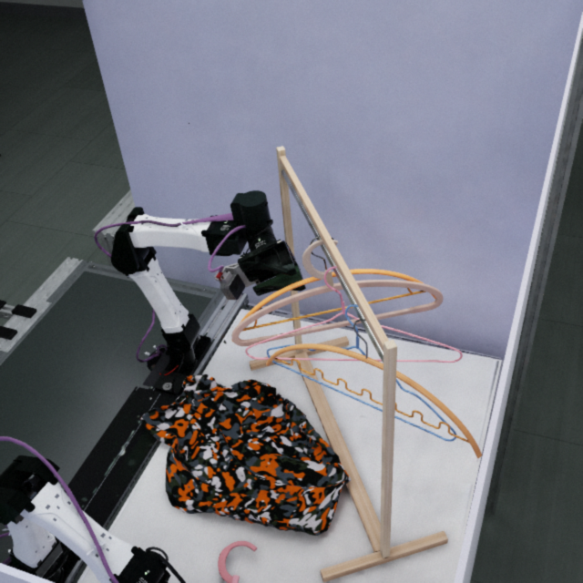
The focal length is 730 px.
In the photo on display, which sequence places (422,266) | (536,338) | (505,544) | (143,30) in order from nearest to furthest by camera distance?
(143,30), (422,266), (505,544), (536,338)

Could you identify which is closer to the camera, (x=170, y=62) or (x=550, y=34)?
(x=550, y=34)

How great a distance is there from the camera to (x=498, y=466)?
2.190 m

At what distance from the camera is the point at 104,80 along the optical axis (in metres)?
1.763

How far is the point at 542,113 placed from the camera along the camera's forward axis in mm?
1417

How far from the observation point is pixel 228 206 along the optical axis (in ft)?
6.176

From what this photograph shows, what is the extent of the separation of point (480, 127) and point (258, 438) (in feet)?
2.762

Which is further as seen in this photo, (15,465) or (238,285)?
(238,285)

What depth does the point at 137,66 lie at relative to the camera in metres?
1.701

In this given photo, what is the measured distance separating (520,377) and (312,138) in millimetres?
839

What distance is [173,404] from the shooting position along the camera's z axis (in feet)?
5.825

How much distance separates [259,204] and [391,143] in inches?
13.76

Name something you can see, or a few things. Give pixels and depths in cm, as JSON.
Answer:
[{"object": "orange notched hanger", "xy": [338, 351], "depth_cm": 122.6}, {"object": "pink hanger", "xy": [222, 574], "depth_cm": 141.4}, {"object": "wooden clothes rack", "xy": [323, 412], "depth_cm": 171.5}, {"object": "beige hanger", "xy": [438, 300], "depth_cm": 141.8}, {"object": "camouflage garment", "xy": [235, 460], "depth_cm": 162.8}]

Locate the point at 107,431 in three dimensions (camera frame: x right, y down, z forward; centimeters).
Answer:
(-43.6, 33.2, 173.4)

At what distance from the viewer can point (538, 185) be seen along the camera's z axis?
1.520 metres

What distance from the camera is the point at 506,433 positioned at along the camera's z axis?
2.079 meters

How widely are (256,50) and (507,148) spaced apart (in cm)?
56.7

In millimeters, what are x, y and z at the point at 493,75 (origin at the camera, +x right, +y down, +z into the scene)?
(388, -416, 1404)
